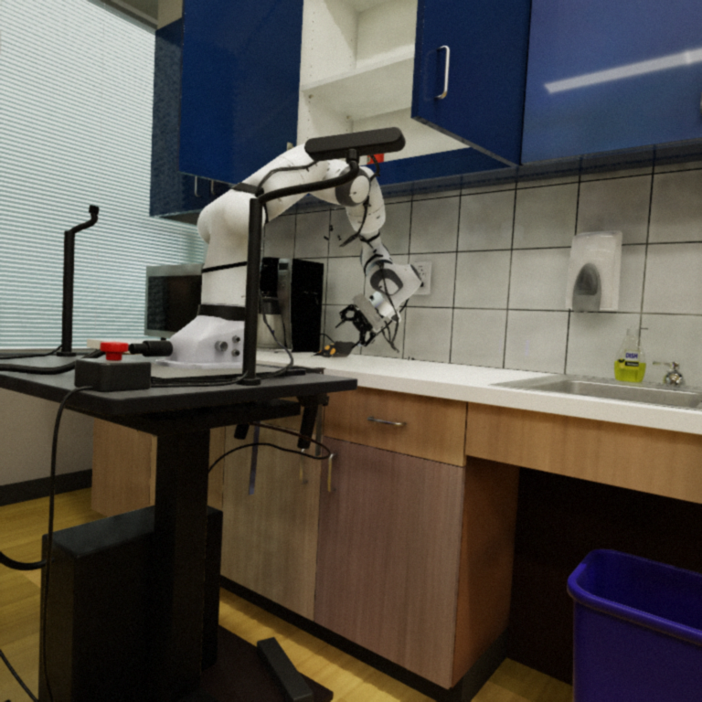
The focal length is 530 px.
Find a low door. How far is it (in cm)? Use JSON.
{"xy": [408, 610], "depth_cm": 136.1}
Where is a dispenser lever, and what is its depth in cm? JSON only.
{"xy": [590, 284], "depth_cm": 154.3}
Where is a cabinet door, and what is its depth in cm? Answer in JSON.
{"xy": [474, 67], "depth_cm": 124.8}
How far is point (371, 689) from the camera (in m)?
1.435
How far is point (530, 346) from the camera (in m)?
1.763
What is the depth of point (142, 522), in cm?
121.9
